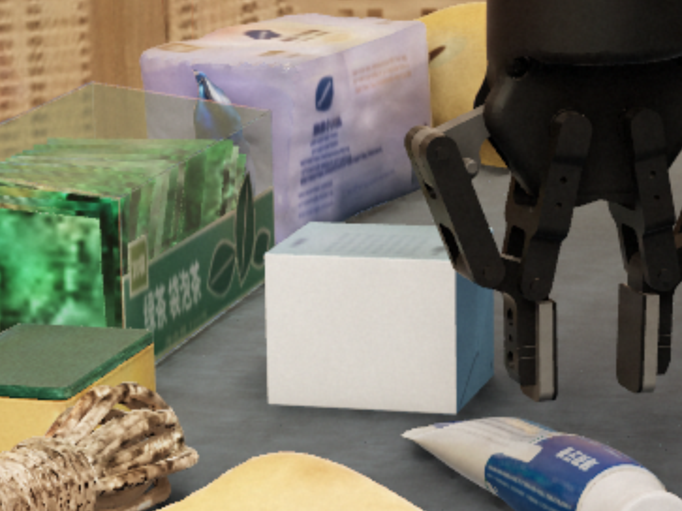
does the spot at (149, 23) exceed 480 centimetres in distance from the camera
Return a boolean.
Answer: false
how far away is the spot at (399, 74) from the camera in this shot
(Unit: centimeters) Just the number.
Answer: 170.7
Camera distance of the box seen at (335, 318) (centimeters)? Just the number.
Answer: 125.7
Is the spot at (532, 64) more in the foreground than the spot at (431, 325)? Return a boolean.
Answer: true
What is the distance between the spot at (149, 23) and the box seen at (335, 318), measured point to point (centimeters)? Just the number.
Answer: 90.4
Judging from the image, how far is the spot at (399, 74) from the spot at (25, 485) (centimeters)? Just the number.
Answer: 69.9
The spot at (25, 485): less than 300 centimetres from camera? Return a boolean.
Answer: true
How far away does the spot at (534, 247) sit from the point where this was shot (centimeters)? Just the number.
Answer: 104.7
